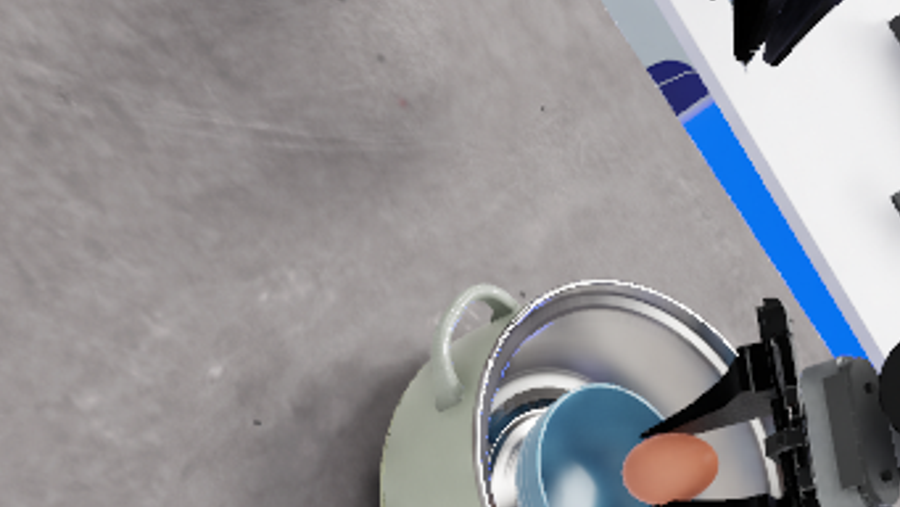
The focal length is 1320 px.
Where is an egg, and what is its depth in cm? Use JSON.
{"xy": [669, 468], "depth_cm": 75.8}
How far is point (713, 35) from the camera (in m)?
1.151
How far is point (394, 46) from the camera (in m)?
0.960
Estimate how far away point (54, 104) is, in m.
0.807
